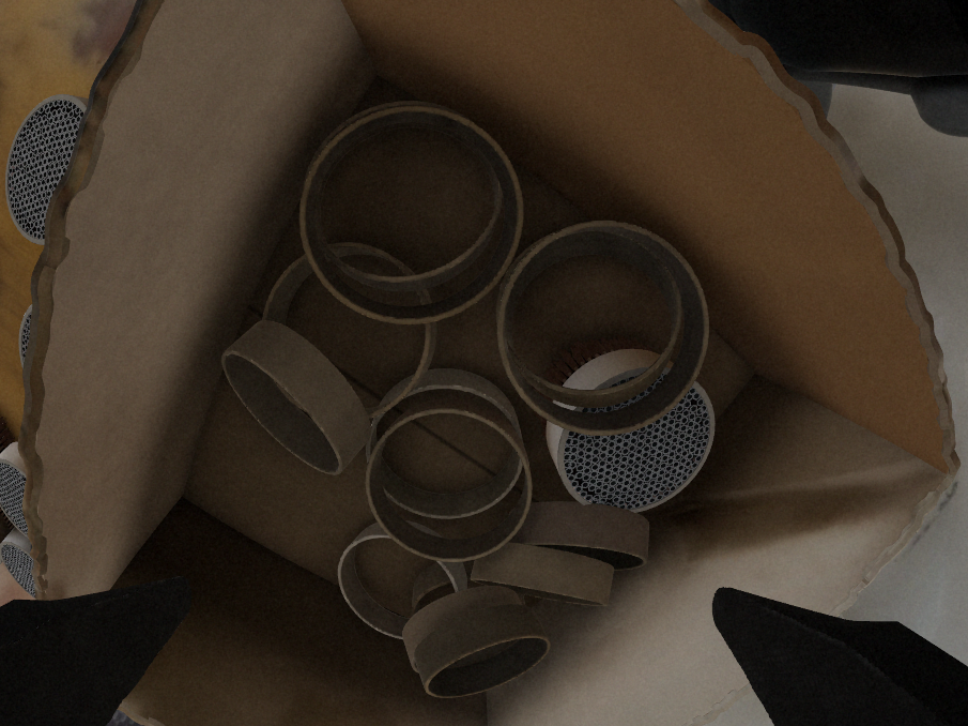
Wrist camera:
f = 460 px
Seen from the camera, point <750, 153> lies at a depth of 96 mm.
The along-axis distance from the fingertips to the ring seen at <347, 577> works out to 224 mm.
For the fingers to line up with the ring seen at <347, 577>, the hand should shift 92 mm to the left.
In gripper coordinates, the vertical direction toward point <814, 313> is up.
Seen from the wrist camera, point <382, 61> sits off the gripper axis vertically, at 186 mm up.
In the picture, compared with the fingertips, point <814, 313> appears higher.
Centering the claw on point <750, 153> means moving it 79 mm to the right and 102 mm up.
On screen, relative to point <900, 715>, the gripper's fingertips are higher.
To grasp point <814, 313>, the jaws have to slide right.
